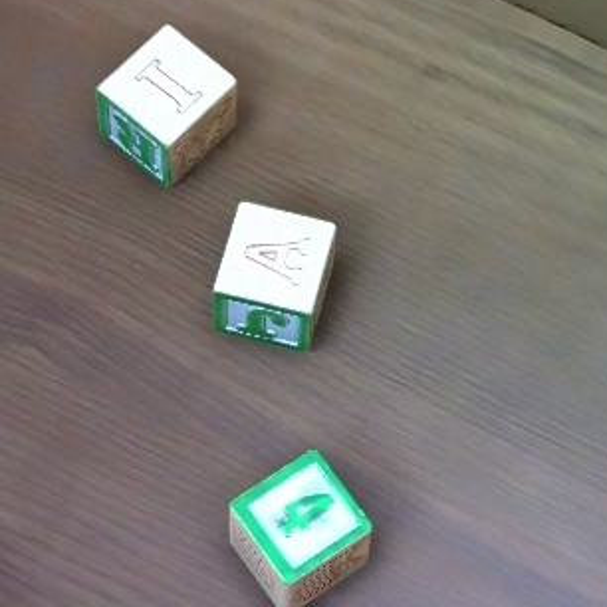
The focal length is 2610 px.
Let's figure out how wide the wooden alphabet block at (250, 300) is.
Close to 3.3 centimetres.
How far back from the lens is the wooden toy block at (286, 510)?
The camera is 72.6 centimetres from the wooden toy block at (286, 510).
